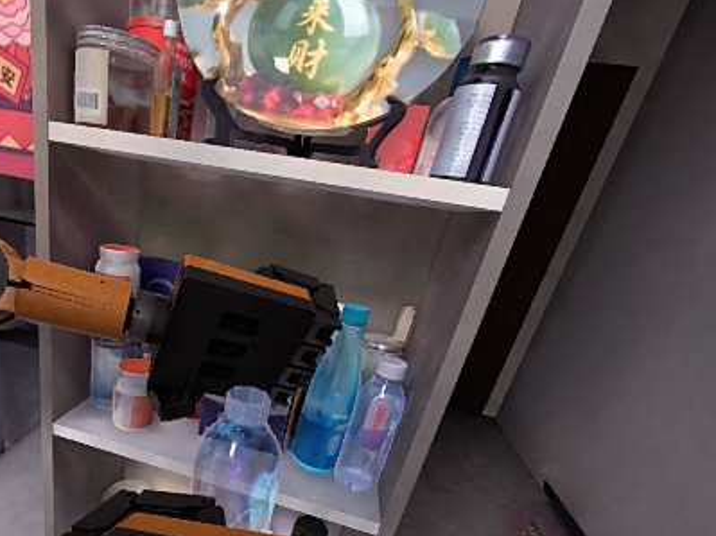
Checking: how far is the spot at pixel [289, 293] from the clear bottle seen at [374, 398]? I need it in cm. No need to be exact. 20 centimeters.
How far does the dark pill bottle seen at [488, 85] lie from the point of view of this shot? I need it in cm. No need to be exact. 44 centimeters.
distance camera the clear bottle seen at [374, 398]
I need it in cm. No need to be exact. 49 centimeters.
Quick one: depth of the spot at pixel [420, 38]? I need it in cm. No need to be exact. 48 centimeters.
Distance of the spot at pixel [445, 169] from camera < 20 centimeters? Nope.
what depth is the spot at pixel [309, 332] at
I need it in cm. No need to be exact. 36 centimeters.
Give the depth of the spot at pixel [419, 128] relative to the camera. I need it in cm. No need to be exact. 52 centimeters.
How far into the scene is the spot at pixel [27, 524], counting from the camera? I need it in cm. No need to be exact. 101 centimeters.
